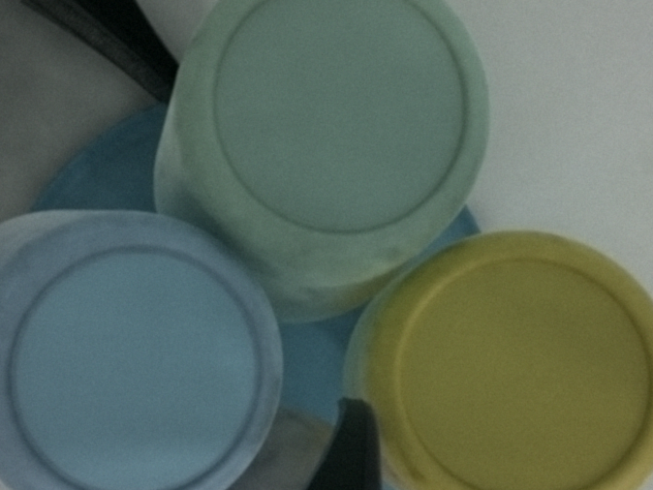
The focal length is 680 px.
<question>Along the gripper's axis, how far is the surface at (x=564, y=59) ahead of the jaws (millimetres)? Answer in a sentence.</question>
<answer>Along the tool axis, the surface at (x=564, y=59) sits beyond the tool tip by 194 millimetres.</answer>
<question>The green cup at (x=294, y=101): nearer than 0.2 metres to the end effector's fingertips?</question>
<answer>yes</answer>
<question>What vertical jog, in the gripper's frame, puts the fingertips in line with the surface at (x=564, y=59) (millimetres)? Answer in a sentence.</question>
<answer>In the gripper's frame, the vertical correction needed to align with the surface at (x=564, y=59) is 49 millimetres up.</answer>
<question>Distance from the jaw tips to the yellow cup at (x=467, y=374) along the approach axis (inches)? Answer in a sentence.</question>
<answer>Moving straight along its axis, the tool tip reaches the level of the yellow cup at (x=467, y=374) after 0.6 inches.</answer>
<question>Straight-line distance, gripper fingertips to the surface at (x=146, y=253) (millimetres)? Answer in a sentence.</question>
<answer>From the end effector fingertips to the surface at (x=146, y=253) it is 82 millimetres.</answer>
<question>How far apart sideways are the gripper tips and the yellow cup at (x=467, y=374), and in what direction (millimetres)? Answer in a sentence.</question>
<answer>The TCP must translate sideways to align with the yellow cup at (x=467, y=374), by 20 millimetres left.</answer>
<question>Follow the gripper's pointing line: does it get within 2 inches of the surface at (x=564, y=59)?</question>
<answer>no</answer>
